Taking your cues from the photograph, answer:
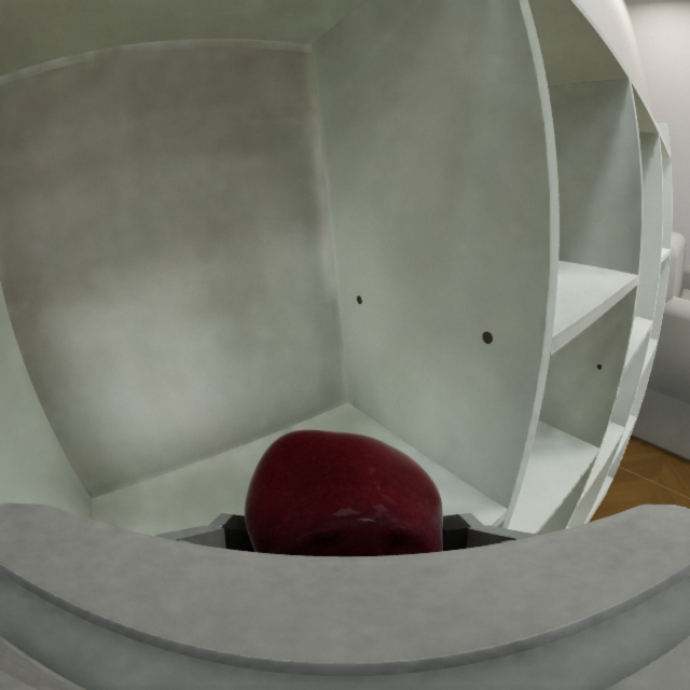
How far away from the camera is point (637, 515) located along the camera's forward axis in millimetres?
61

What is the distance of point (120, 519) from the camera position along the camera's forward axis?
20.3cm

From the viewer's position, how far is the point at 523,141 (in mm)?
123

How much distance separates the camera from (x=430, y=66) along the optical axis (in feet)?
0.473

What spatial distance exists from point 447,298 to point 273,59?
0.785ft

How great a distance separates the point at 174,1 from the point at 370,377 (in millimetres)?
329

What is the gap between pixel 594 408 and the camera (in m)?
0.371

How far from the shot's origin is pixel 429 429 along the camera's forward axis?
0.807 ft

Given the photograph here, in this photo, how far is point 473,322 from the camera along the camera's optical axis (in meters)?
0.185

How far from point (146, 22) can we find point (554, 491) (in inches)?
22.74

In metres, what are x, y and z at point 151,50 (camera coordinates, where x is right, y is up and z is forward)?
(-0.143, 0.218, 0.158)

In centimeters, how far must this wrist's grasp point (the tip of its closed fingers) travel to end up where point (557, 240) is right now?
15.9

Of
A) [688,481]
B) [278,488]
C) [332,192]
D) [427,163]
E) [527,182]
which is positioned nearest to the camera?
[278,488]

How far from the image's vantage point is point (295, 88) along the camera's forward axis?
0.230 m

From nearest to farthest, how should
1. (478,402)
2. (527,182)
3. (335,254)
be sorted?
(527,182), (478,402), (335,254)

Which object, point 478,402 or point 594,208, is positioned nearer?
point 478,402

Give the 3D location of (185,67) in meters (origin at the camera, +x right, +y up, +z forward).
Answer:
(-0.119, 0.208, 0.178)

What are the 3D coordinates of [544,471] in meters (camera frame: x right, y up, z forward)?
(0.250, -0.159, 0.360)

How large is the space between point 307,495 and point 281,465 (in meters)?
0.016

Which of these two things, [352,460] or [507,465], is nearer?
[352,460]

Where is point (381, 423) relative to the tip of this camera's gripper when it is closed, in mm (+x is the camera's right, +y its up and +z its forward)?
(32, 2, 188)

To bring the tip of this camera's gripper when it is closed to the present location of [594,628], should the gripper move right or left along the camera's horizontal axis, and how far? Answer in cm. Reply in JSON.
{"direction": "right", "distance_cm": 4.0}

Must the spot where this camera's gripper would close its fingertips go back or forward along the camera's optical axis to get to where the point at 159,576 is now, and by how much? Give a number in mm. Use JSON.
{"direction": "back", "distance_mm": 67}

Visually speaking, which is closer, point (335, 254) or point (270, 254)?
point (270, 254)

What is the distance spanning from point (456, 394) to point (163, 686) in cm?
21.1

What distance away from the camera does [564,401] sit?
0.412 meters

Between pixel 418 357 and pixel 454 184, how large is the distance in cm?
11.8
